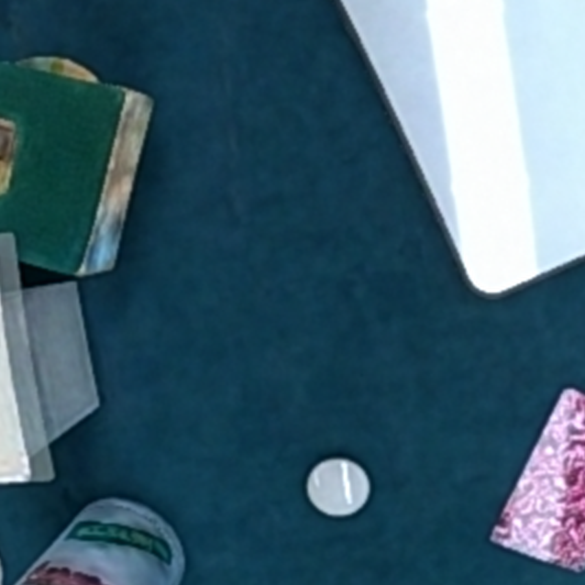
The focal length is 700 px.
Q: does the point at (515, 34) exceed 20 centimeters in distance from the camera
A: yep
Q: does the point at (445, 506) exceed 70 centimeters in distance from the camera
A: nope
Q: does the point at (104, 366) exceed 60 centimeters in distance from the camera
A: nope
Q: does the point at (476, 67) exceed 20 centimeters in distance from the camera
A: yep
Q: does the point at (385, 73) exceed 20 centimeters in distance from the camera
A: yep
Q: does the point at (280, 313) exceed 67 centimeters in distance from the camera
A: nope
